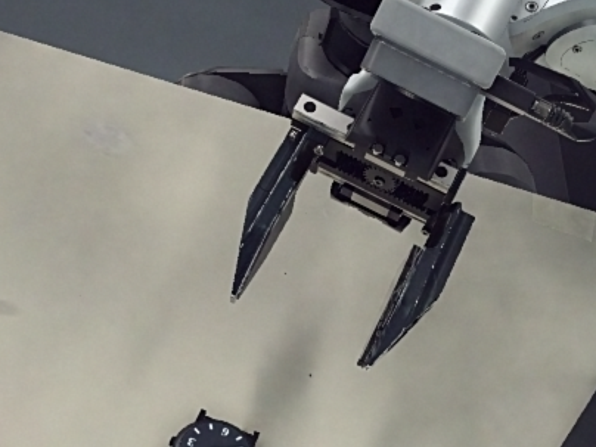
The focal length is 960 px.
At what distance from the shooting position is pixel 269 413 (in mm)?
430

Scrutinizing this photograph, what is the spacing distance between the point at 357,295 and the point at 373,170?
0.115 m

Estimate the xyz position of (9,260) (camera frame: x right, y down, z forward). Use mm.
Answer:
(-136, 18, 456)

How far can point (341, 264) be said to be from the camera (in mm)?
516

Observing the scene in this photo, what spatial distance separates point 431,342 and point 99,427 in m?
0.179

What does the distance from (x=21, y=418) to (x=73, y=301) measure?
0.070 metres

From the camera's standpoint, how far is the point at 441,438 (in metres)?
0.446

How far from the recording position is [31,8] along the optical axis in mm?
1984

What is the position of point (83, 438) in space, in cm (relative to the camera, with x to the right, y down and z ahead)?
(-8.9, 9.0, 39.5)

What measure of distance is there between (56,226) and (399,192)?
177 millimetres

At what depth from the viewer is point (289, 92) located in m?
0.739

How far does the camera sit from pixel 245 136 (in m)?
0.576

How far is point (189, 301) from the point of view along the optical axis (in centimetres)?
46.7

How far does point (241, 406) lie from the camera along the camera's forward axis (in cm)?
42.9

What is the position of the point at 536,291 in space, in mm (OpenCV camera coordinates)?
(137, 39, 544)

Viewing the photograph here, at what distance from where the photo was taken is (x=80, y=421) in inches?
15.80
